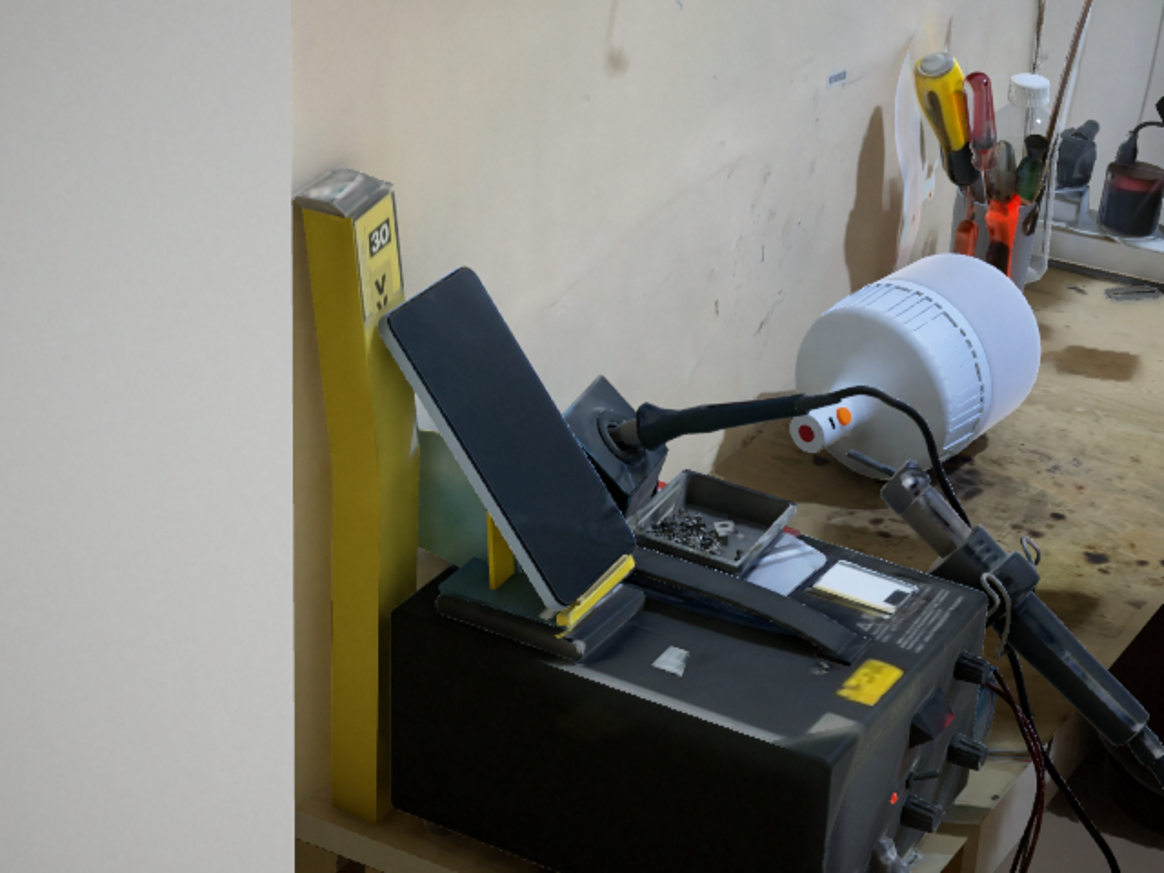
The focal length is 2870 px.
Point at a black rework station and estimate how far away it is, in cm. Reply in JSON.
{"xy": [559, 786], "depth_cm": 147.6}
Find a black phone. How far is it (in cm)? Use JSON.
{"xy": [537, 499], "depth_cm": 146.0}
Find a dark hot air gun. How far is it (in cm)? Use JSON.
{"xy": [1119, 728], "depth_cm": 155.7}
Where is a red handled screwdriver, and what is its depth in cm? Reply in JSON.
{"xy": [984, 128], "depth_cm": 202.0}
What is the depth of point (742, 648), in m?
1.471
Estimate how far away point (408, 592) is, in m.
1.526
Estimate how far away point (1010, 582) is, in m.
1.552
